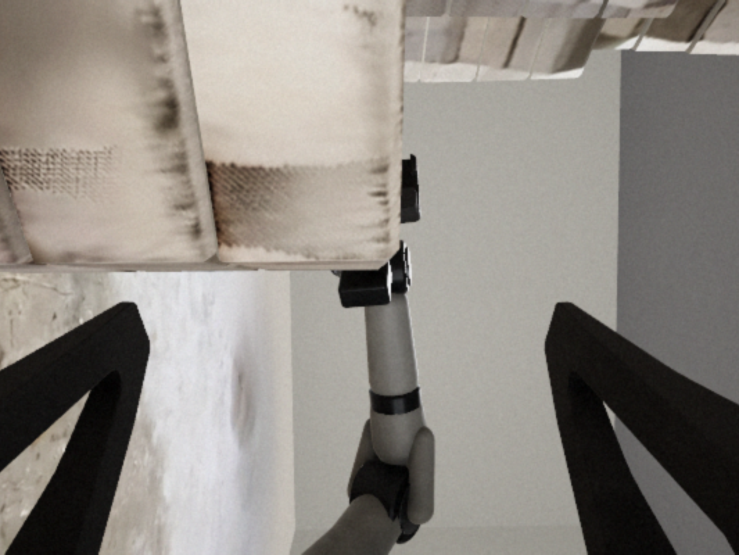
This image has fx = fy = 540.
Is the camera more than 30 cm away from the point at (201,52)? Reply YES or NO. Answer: NO
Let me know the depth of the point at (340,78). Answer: 18.0 cm
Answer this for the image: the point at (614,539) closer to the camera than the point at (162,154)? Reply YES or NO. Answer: YES
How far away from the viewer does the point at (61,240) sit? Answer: 20.7 cm
